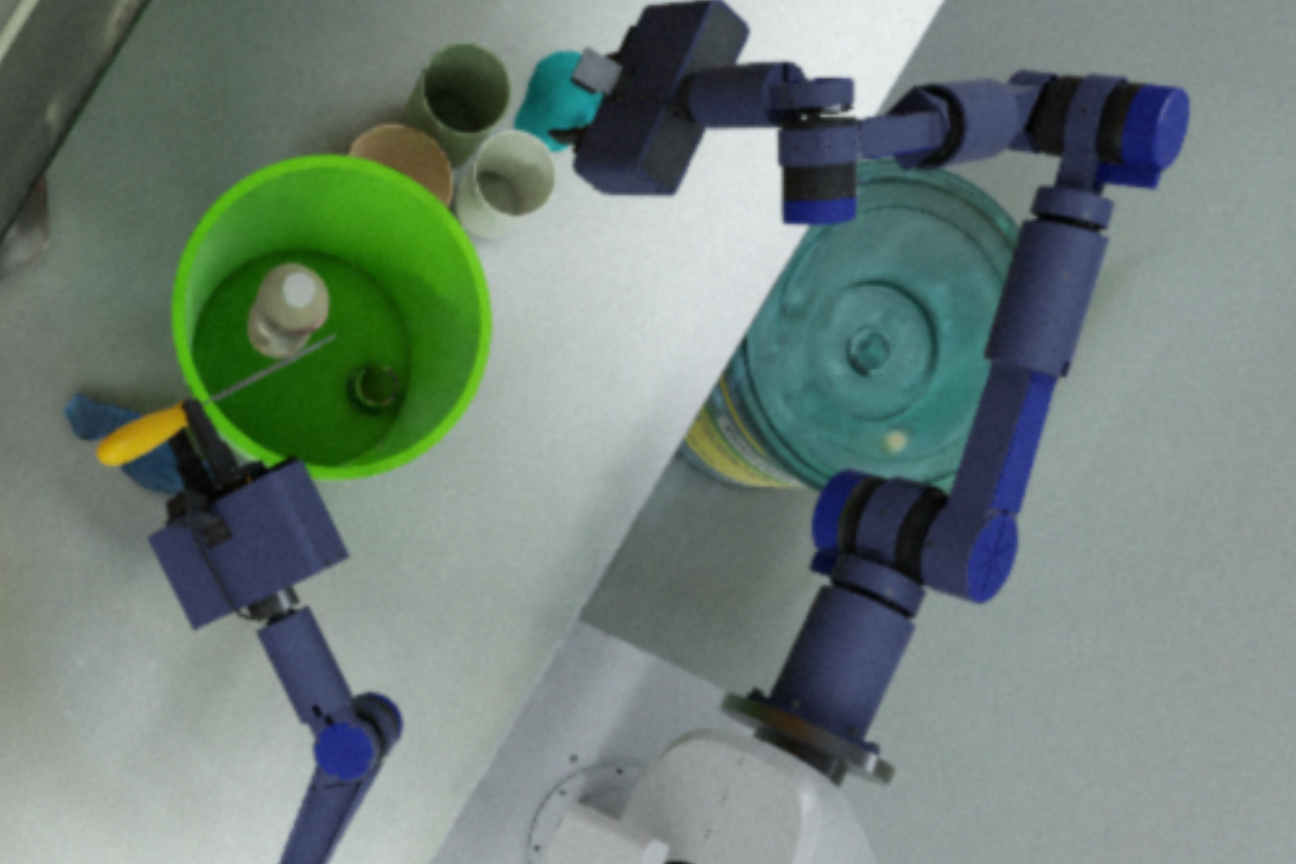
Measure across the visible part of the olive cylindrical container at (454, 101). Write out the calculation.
Real size ~ 10.2 cm
Opposite edges: (427, 134), (495, 54)
Size in pixels = sqrt((495 - 427)**2 + (134 - 54)**2) = 105 px
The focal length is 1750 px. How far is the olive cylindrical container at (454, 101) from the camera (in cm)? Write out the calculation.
Distance = focal length * real size / size in pixels = 1750 * 10.2 / 105 = 170.0 cm
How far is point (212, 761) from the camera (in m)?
1.899
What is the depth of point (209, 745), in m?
1.897
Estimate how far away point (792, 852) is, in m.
1.455
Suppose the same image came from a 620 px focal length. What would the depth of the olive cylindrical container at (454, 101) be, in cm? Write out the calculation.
Distance = focal length * real size / size in pixels = 620 * 10.2 / 105 = 60.2 cm
